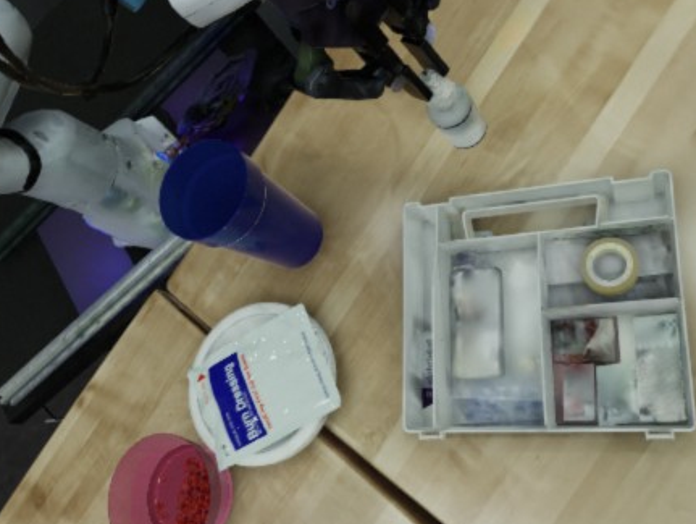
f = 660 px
Give the depth of the white compartment tray near (506, 298) relative to the camera.
1: 57 centimeters 2: 96 centimeters
1
Give the depth of the white packet near (244, 414) relative to the camera.
1: 28 centimeters 2: 13 centimeters 3: 137 centimeters 4: 62 centimeters
4
Give the depth of the blue cup near (228, 217) relative to the camera.
1: 503 centimeters 2: 128 centimeters 3: 65 centimeters 4: 254 centimeters
3
